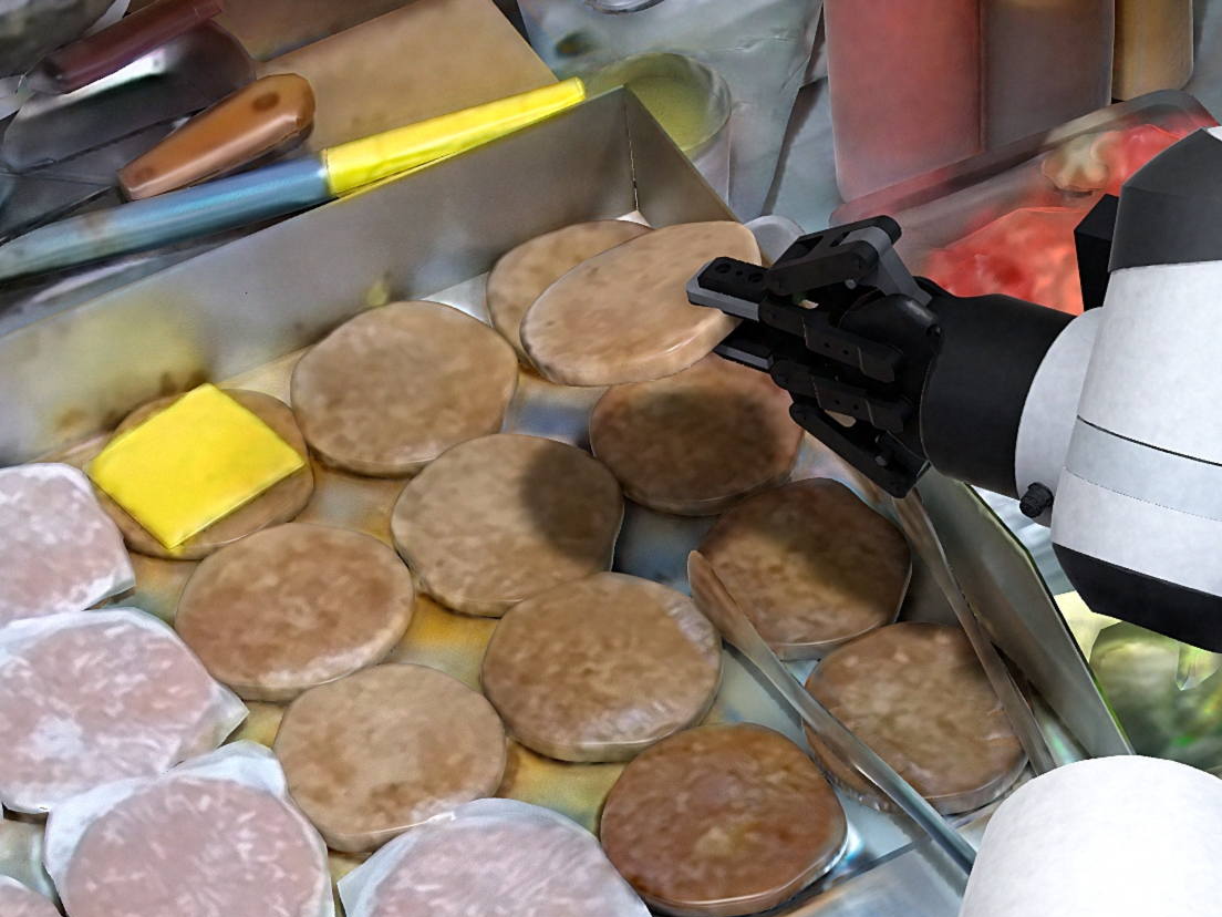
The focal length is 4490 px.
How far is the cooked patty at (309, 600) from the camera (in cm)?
198.9
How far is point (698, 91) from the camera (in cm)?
226.5
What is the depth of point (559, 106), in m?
2.094
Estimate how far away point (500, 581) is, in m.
1.962
